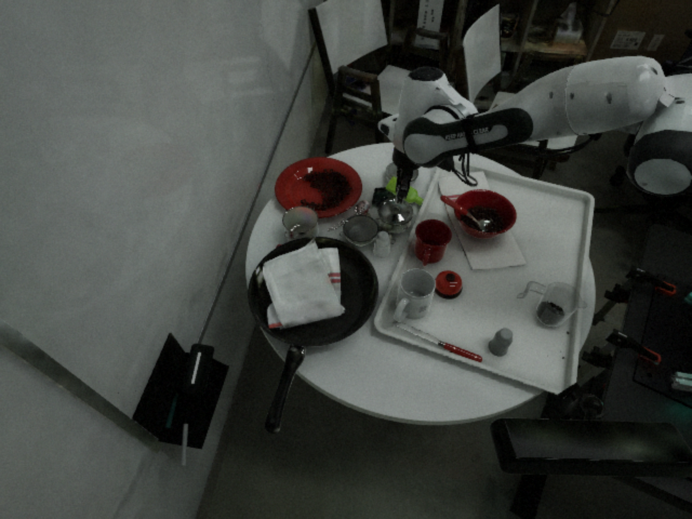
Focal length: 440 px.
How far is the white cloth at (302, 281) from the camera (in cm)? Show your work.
True size: about 17.4 cm
Edges: (299, 248), (307, 323)
Size in pixels = sqrt((307 - 299)^2 + (323 - 248)^2) = 75 px
Depth = focal length * true size / size in pixels = 440 * 17.4 / 75 = 102.1 cm
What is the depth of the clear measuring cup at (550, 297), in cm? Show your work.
True size: about 10.5 cm
Edges: (534, 281), (569, 316)
Size in pixels = sqrt((569 - 534)^2 + (316 - 281)^2) = 49 px
Depth = focal length * true size / size in pixels = 440 * 10.5 / 49 = 94.3 cm
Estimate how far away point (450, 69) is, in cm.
243.3
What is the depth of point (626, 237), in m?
2.127
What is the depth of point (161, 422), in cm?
102.5
